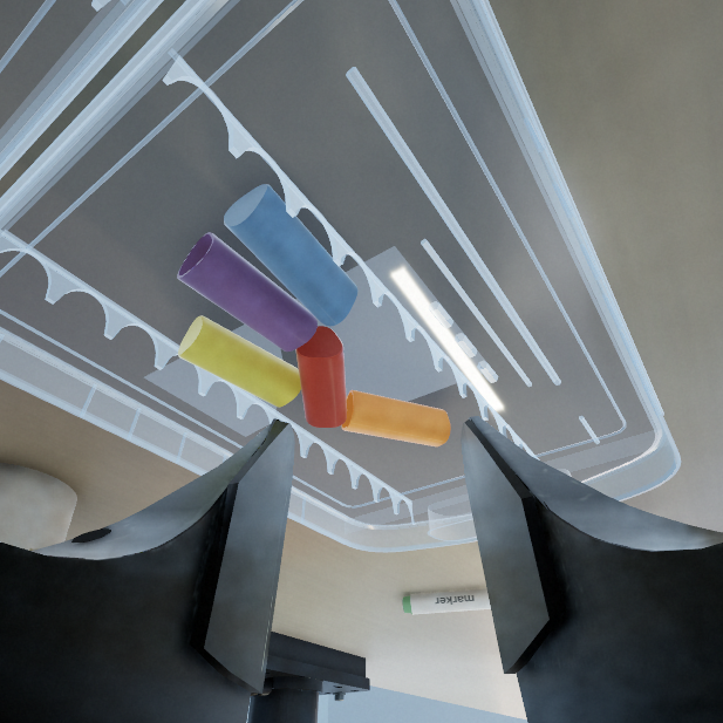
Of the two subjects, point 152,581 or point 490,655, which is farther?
point 490,655

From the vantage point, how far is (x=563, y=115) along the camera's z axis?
0.299ft

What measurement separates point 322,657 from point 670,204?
1.606 feet

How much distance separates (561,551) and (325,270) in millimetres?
71

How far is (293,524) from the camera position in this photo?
242mm

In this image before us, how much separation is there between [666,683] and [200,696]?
71 mm

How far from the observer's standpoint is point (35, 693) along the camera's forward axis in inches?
1.74

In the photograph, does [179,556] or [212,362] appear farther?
[212,362]

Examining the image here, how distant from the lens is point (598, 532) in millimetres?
67

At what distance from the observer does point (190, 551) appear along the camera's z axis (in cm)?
7.8

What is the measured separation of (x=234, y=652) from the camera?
0.304 feet

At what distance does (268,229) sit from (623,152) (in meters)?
0.072

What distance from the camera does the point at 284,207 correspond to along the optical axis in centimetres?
9.8

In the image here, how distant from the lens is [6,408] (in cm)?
16.5

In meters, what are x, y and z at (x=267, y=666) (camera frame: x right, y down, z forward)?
(-0.077, 0.250, 0.402)

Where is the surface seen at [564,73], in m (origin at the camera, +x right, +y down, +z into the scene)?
(0.036, -0.051, 0.085)

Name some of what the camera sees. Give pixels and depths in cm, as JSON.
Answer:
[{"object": "blue cap", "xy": [327, 285], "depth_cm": 10.8}, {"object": "orange cap", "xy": [383, 417], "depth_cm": 14.6}, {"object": "purple cap", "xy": [211, 281], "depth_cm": 10.5}, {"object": "white marker", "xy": [411, 604], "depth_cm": 33.0}, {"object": "yellow cap", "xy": [212, 349], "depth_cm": 12.3}, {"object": "red cap", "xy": [322, 357], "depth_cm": 12.4}]

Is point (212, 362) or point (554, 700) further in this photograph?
point (212, 362)
